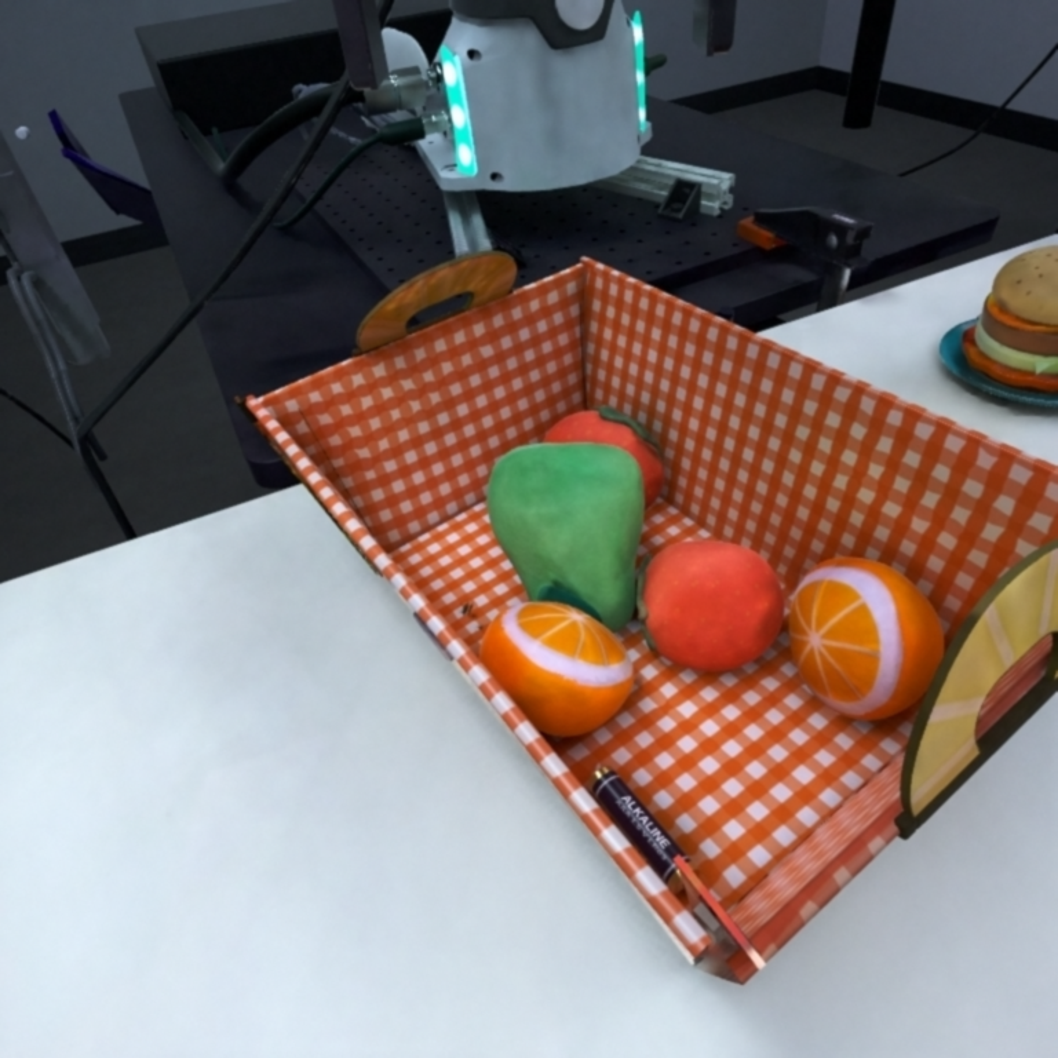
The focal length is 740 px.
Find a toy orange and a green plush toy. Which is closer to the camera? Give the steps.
Toy orange: pixel (836, 615), depth ≈ 25.3 cm
Green plush toy: pixel (542, 503), depth ≈ 28.2 cm
Comparison: 25.3 < 28.2
Closer: toy orange
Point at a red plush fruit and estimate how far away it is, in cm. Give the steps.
Pixel: (732, 599)
Edge pixels: (636, 605), (784, 605)
Size in pixels = 784 - 636 = 148 px
True size ≈ 5.4 cm
Distance = focal length · true size / size in pixels = 740 · 5.4 / 148 = 27.0 cm
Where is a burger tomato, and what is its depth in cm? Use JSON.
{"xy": [1006, 372], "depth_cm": 40.5}
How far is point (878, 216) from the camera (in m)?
0.598
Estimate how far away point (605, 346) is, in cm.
36.6
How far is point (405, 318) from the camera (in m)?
0.312
